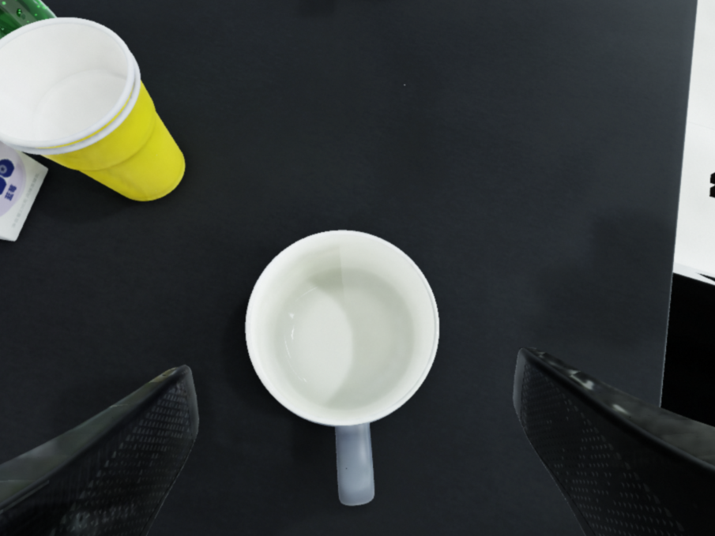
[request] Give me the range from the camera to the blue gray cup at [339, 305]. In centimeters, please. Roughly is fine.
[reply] 24 cm
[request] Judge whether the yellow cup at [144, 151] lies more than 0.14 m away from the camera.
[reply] yes
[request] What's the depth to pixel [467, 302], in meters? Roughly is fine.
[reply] 0.24 m
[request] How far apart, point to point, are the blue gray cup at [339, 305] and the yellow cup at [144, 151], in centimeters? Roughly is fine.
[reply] 14 cm
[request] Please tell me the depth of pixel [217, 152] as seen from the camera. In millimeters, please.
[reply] 270 mm
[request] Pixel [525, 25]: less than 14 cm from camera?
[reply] no
